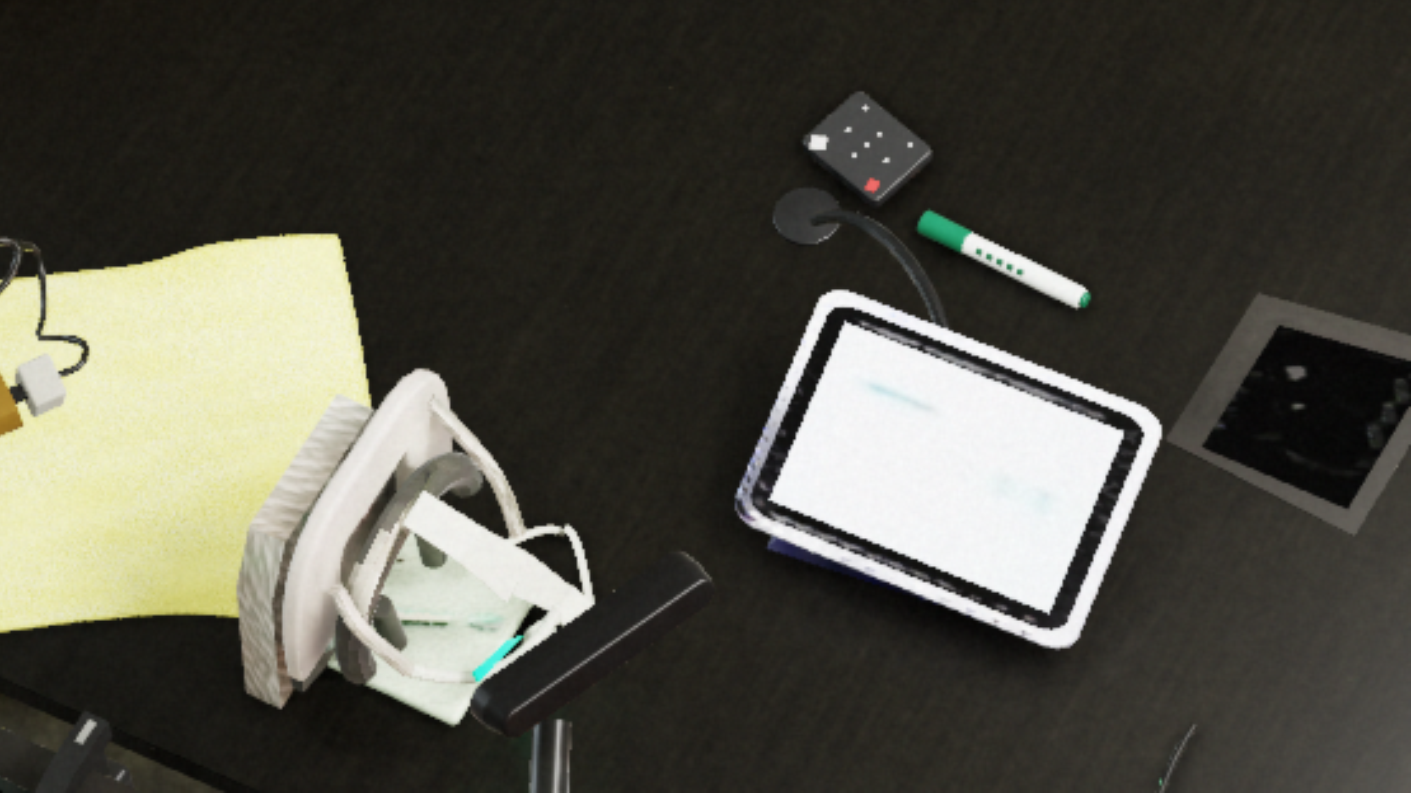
The longest measurement of the tablet at pixel (964, 440) is around 0.9 feet.
Measured across, the tablet at pixel (964, 440) comes to 0.6 feet.
The tablet at pixel (964, 440) sits 14.1 feet from the camera.
